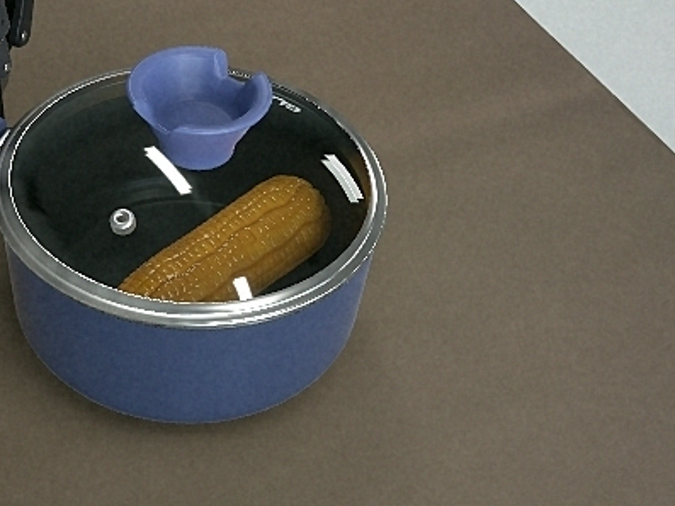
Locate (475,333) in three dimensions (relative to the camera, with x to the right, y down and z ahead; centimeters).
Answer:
(7.0, 4.1, 53.2)

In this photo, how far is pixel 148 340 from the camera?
41.5cm

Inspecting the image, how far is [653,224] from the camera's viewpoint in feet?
1.989

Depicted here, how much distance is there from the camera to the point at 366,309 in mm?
534

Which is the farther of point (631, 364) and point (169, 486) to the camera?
point (631, 364)

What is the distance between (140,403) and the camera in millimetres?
447

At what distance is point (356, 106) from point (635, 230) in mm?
185

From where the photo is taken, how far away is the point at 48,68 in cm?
64.0

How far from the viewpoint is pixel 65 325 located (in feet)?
1.407

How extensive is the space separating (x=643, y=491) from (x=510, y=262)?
0.482ft

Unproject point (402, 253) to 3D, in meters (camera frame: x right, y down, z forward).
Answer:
(0.035, 0.000, 0.566)

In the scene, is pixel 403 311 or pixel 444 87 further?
pixel 444 87

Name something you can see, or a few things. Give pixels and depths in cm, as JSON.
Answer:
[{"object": "blue pot", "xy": [92, 352], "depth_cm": 43.2}, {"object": "clear lid", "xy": [164, 167], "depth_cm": 44.1}]

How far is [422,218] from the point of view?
588 millimetres

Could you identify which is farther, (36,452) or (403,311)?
(403,311)

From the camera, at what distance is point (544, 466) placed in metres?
0.481

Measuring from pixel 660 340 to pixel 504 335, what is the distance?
0.276 ft

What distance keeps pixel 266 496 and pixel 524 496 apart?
0.378 feet
